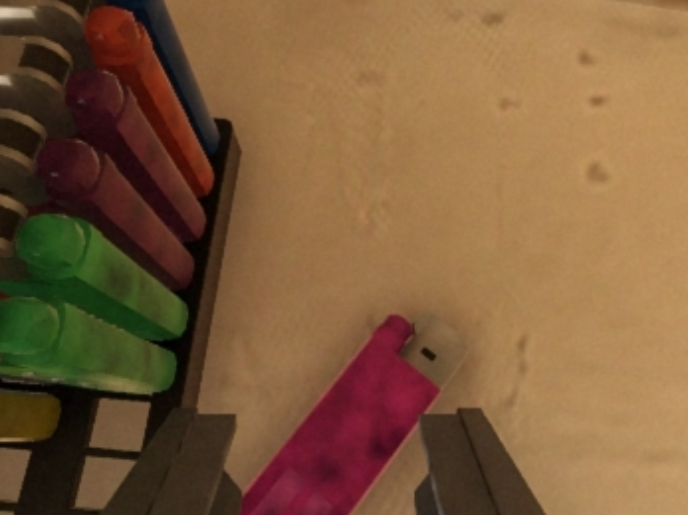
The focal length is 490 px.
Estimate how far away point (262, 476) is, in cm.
12.0
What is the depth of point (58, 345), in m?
0.07
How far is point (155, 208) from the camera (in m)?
0.12
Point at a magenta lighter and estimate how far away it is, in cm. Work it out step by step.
Location: (340, 458)
Opposite edges: (302, 420), (379, 477)
Size in pixels = √((379 - 302)² + (477 - 420)²) = 96 px
Real size ≈ 2.3 cm
Depth = focal length × real size / size in pixels = 490 × 2.3 / 96 = 11.7 cm
